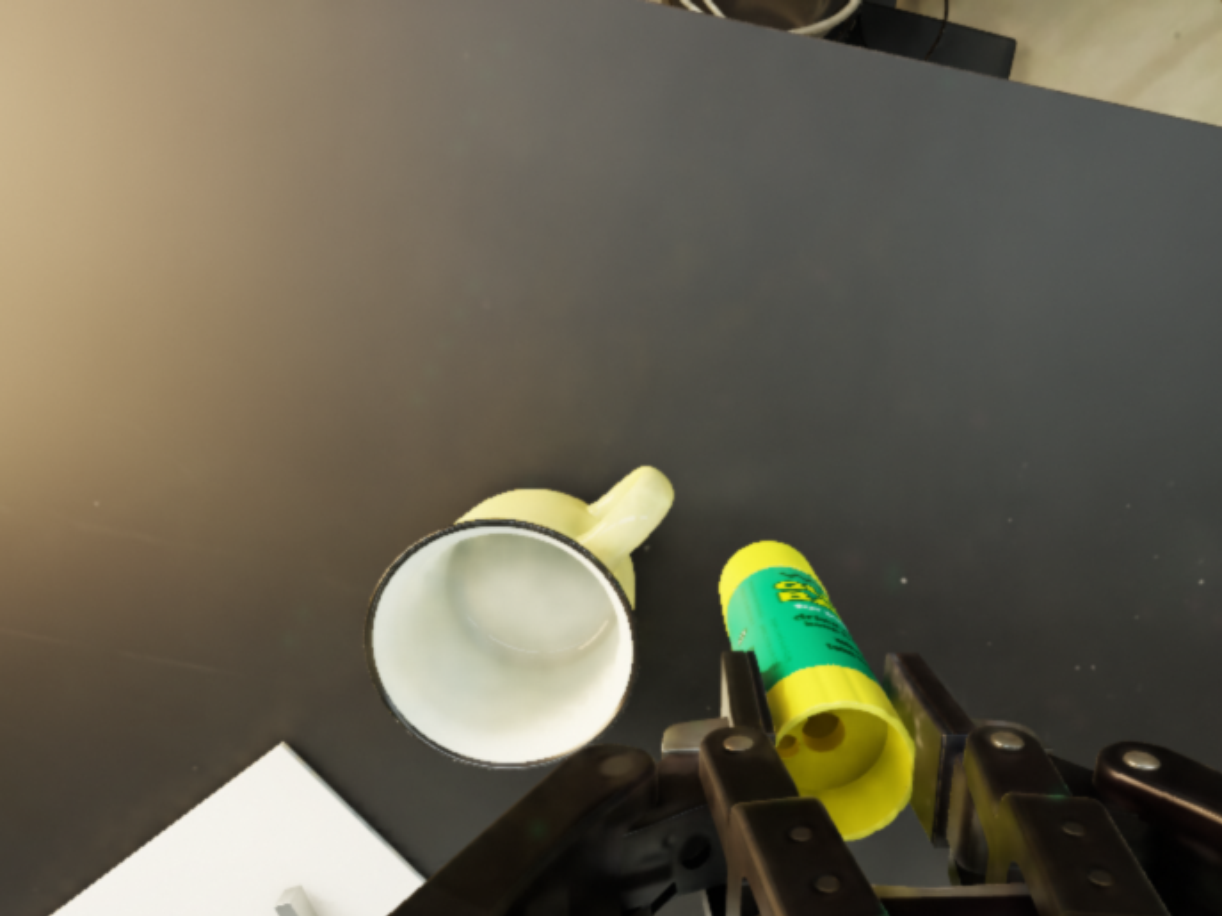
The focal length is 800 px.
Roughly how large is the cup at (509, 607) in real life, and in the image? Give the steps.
Physical span ≈ 11.0 cm
Opposite edges: (477, 766), (533, 489)
Span in the image = sqrt((533 - 477)^2 + (766 - 489)^2) = 283 px
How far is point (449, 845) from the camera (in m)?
0.404
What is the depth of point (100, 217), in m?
0.317
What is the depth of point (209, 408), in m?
0.339
